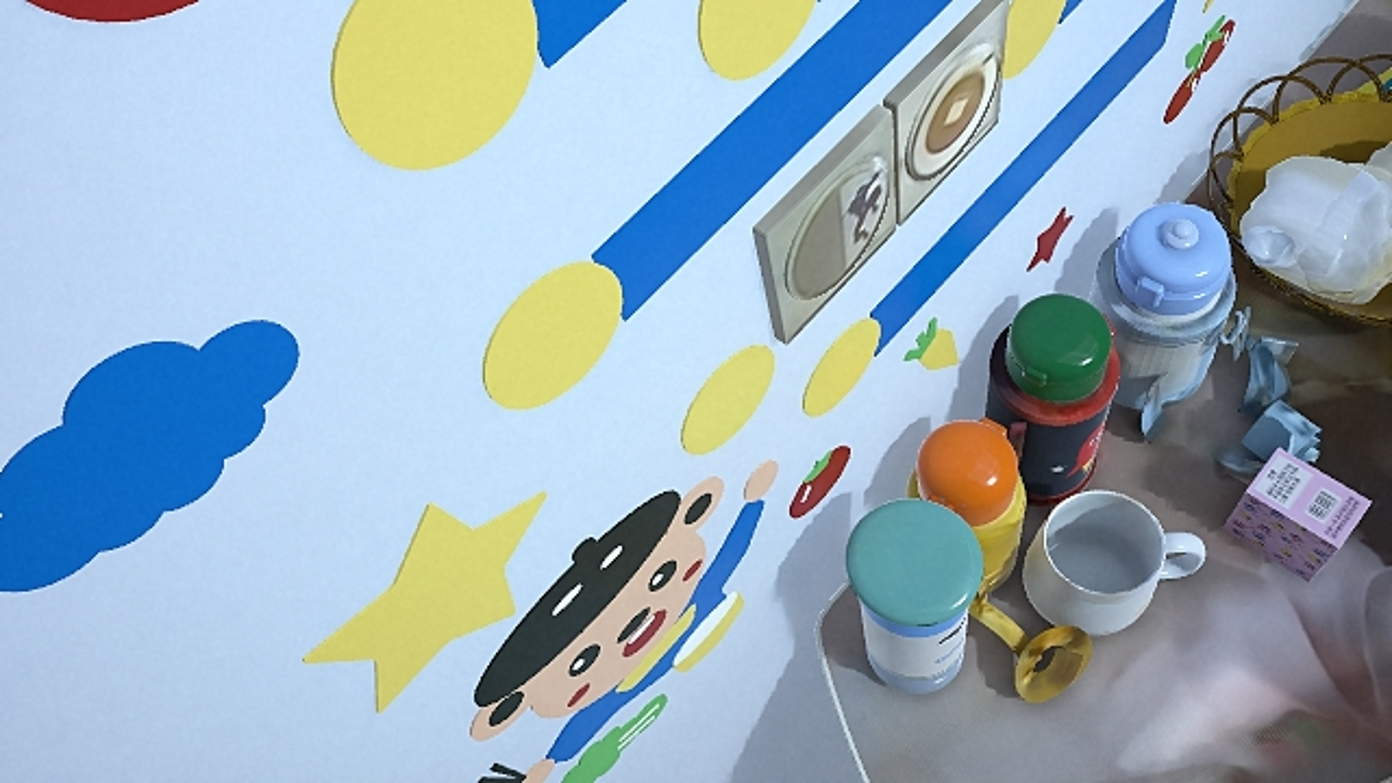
| the white mug grasp width | 0.089 meters. |
| the orange yellow flask at pixel 1005,538 range from camera | 0.802 meters. |
